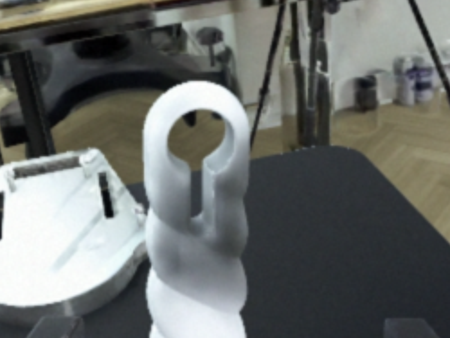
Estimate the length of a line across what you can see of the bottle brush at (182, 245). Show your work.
Real size ≈ 2.0 cm
Opposite edges: (145, 245), (244, 245)
Size in pixels = 244 - 145 = 99 px
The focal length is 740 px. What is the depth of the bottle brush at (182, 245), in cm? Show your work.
Depth = focal length * real size / size in pixels = 740 * 2.0 / 99 = 14.9 cm
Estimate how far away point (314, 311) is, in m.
0.593
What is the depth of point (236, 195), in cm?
14.7
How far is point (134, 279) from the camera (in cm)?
65.7
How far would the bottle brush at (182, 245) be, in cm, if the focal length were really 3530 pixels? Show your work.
Depth = focal length * real size / size in pixels = 3530 * 2.0 / 99 = 71.3 cm
